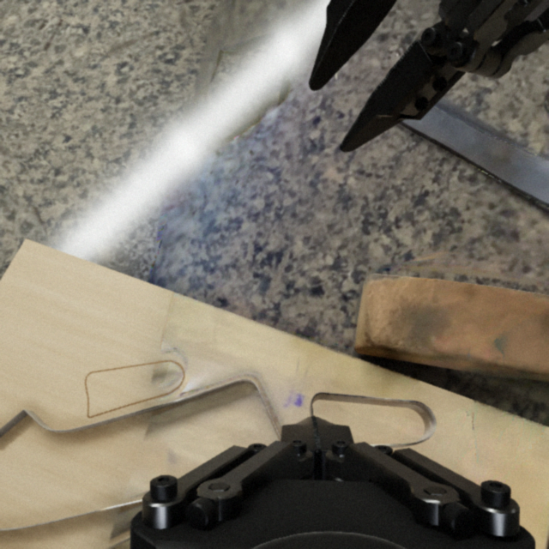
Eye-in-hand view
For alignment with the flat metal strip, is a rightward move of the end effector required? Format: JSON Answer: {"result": true}
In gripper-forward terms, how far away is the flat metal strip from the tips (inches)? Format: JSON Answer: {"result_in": 4.5}
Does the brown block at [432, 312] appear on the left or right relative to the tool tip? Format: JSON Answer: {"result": "right"}
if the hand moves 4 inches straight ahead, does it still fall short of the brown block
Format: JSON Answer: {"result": false}
